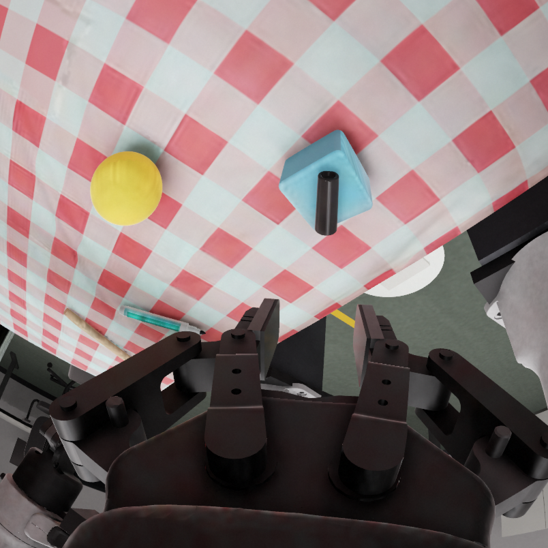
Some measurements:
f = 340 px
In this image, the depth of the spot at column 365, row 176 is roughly 24.0 cm.
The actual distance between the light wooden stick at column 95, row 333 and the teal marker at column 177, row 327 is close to 19.1 cm.
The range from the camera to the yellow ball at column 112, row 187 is 22.8 cm.
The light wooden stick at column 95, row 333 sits 51.3 cm from the camera.
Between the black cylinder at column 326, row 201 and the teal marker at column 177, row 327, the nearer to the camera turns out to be the black cylinder.
